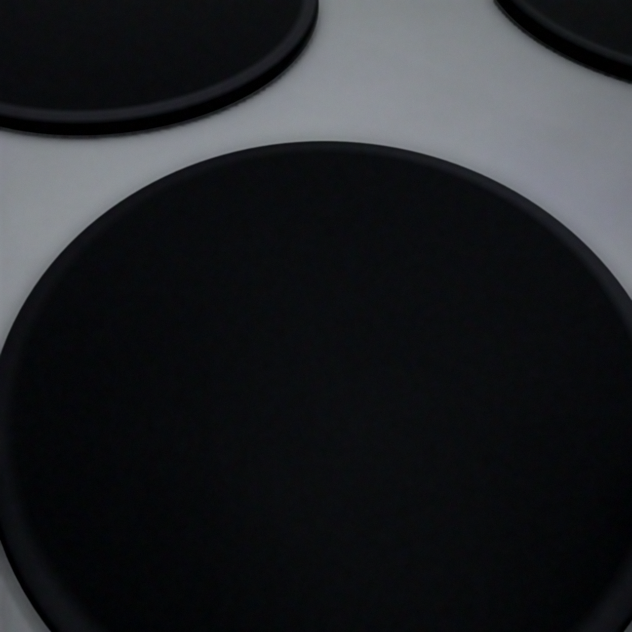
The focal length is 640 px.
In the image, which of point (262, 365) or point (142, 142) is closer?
point (262, 365)

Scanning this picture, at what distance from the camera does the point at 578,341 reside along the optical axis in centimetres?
11.0

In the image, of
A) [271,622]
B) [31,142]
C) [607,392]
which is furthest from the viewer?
[31,142]

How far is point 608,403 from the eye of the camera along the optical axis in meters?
0.10

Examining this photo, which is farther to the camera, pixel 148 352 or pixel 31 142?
pixel 31 142

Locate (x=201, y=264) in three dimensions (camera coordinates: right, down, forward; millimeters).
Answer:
(-21, -10, 119)

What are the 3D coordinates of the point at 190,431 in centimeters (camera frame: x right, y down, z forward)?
(-1.9, 1.8, 10.0)

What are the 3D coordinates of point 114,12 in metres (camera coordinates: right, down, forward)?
(-0.054, -0.081, 0.171)

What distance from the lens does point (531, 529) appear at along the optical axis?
0.300ft

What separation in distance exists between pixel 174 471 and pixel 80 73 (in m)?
0.11

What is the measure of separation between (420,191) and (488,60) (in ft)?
0.20

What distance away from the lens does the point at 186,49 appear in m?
0.16

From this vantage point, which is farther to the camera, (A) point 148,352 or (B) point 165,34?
(B) point 165,34

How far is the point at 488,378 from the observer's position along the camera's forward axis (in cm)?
10.6

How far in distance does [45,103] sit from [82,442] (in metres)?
0.09

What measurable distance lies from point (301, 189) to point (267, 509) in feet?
0.22

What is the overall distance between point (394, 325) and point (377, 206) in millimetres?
29

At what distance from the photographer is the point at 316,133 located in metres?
0.15

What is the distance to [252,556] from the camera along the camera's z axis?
0.09 meters

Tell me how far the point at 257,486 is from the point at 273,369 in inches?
0.79

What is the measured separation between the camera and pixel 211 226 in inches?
4.91

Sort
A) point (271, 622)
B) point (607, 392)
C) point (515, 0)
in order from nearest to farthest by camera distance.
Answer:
point (271, 622), point (607, 392), point (515, 0)

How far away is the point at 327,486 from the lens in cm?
9.5
